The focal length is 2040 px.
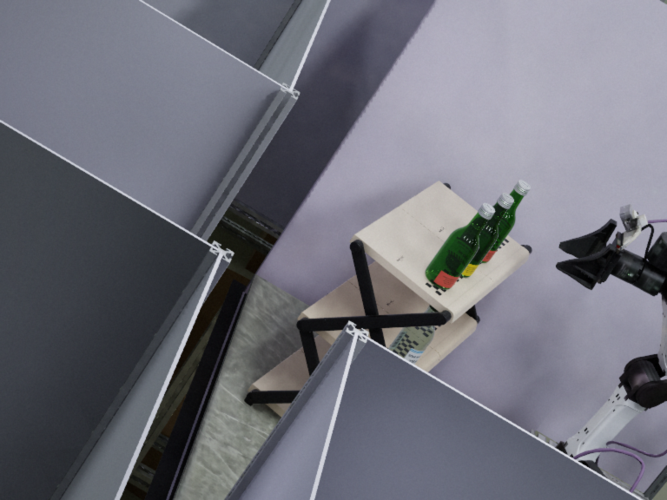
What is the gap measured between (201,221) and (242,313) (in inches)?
48.03

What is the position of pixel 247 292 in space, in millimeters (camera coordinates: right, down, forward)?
(-187, 92, 4457)

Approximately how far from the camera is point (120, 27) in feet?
9.966

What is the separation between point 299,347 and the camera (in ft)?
14.331

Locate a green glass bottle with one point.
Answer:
[448, 257]

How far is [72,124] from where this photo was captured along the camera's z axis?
3.119 meters

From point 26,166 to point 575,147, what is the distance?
1.998 meters

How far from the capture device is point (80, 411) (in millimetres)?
2688

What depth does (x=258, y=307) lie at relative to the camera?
4409 mm

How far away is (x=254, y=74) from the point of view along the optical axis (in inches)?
119.72

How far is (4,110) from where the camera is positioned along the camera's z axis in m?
3.124

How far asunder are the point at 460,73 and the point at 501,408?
0.820 m

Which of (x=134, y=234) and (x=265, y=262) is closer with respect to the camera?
(x=134, y=234)

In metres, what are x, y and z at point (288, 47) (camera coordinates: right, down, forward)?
(-0.082, -0.371, 3.723)

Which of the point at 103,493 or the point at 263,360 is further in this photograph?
the point at 263,360

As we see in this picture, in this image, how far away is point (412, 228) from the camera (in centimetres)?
407.0

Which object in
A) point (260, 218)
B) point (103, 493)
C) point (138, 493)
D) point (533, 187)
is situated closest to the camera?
point (103, 493)

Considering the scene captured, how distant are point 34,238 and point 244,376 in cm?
161.5
